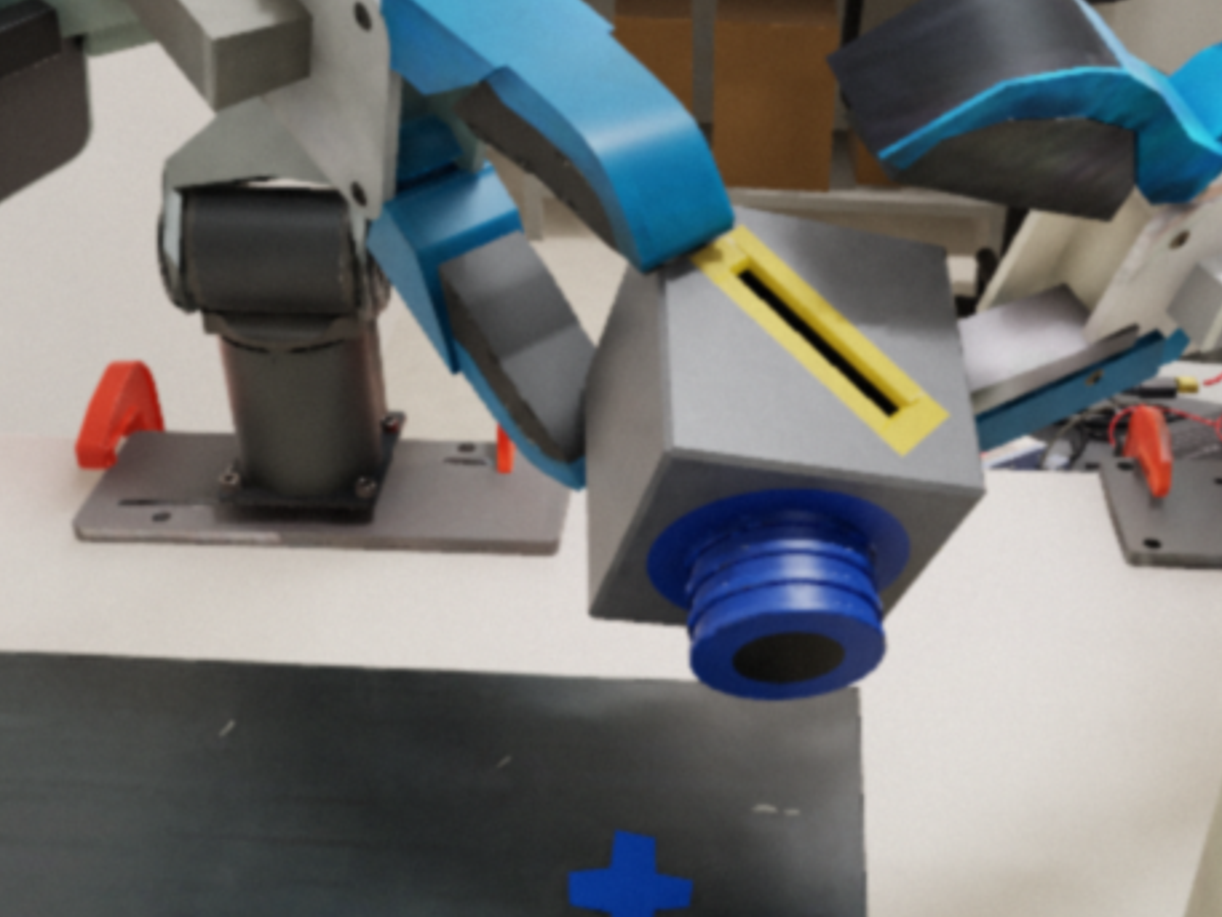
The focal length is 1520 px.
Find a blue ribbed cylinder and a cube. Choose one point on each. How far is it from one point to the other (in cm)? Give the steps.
Blue ribbed cylinder: pixel (806, 602), depth ≈ 30.4 cm
Cube: pixel (806, 386), depth ≈ 31.4 cm
Difference in the image plane ≈ 4.5 cm
Depth difference = 31.4 - 30.4 = 1.0 cm
Straight-line distance = sqrt(difference in the image plane^2 + depth difference^2) = sqrt(4.5^2 + 1.0^2) = 4.6 cm
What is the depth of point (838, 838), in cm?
40.8
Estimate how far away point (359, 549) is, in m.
0.782
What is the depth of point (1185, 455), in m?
0.961
